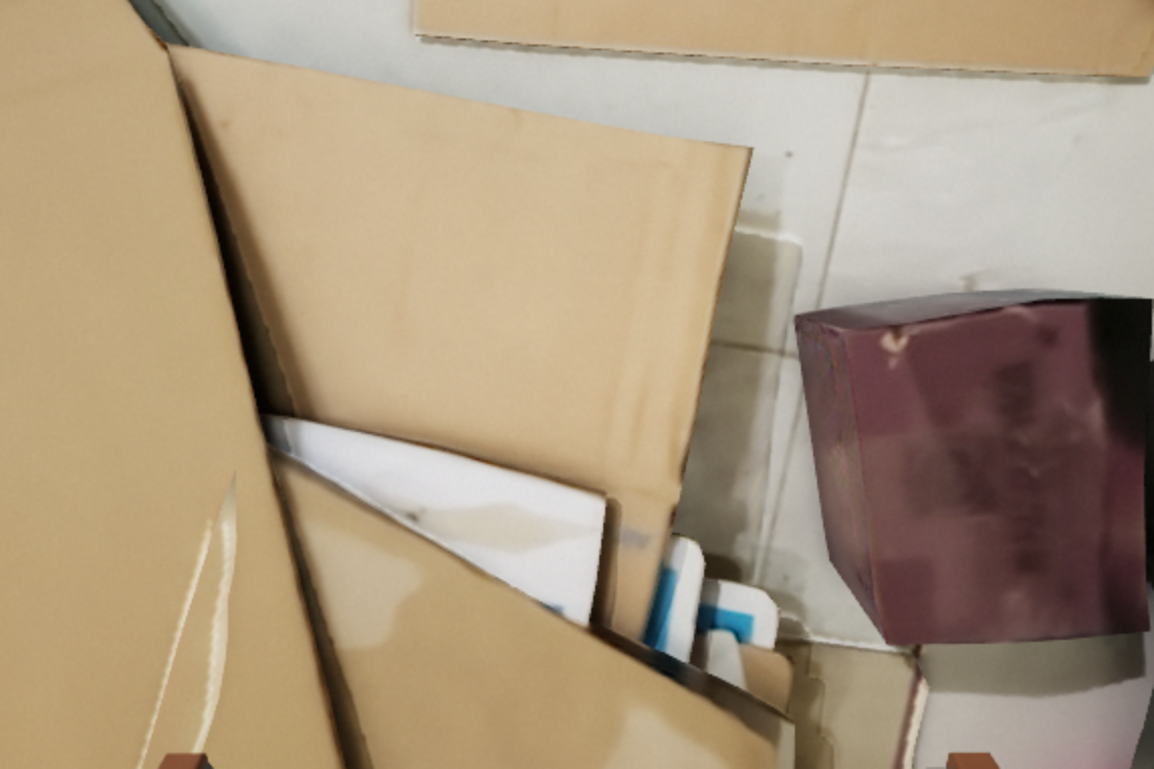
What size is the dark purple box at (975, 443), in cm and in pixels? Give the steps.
Real span ≈ 14.1 cm
Edge pixels: (973, 290), (979, 643)
Span in pixels = √((979 - 973)² + (643 - 290)²) = 353 px
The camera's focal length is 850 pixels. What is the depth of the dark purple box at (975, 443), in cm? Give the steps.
Depth = focal length × real span / span in pixels = 850 × 14.1 / 353 = 34.0 cm
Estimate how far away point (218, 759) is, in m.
0.31
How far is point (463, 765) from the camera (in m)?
0.32
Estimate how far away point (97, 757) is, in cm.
32.4
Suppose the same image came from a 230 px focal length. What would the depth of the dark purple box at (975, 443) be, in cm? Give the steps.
Depth = focal length × real span / span in pixels = 230 × 14.1 / 353 = 9.2 cm
